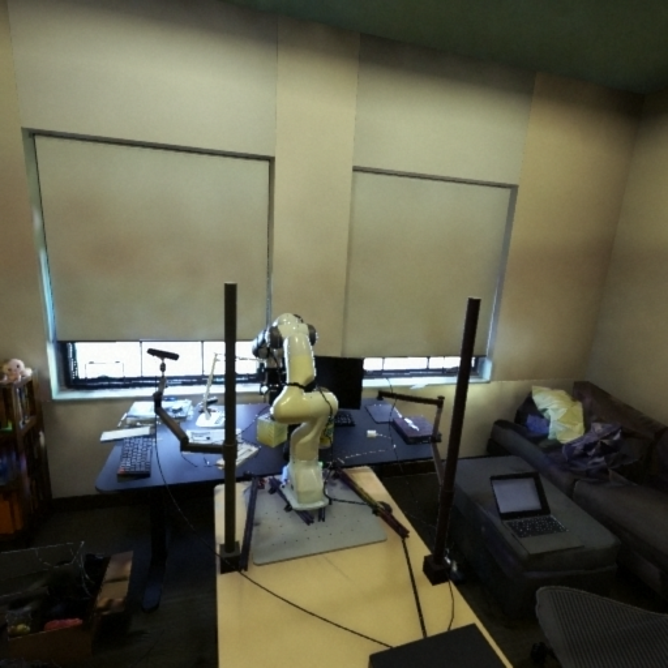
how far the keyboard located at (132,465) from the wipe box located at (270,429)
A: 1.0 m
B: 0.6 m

B

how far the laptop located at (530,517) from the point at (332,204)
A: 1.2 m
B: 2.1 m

B

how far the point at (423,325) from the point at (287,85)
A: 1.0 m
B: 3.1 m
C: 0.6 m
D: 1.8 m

D

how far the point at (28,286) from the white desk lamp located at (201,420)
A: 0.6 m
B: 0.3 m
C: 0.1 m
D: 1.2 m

D

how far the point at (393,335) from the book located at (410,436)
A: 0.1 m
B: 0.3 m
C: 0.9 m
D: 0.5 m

C

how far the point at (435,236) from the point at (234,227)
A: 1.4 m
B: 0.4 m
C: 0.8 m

A

